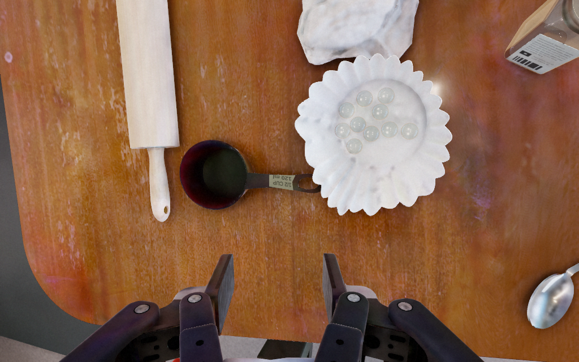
please estimate depth for point column 373, row 232
Report lengths in cm. Tell me briefly.
Somewhere near 37.1 cm.
How far does the black measuring cup @ column 219, row 186 lie from the point of view of this shot in cm? Tell me briefly.
It's roughly 41.4 cm from the lens.
Less than 20 cm from the camera: is that where the rolling pin @ column 143, row 107 is?
no
Depth to point column 31, row 177, please. Report lengths in cm. Tell me briefly.
That's 49.8 cm.
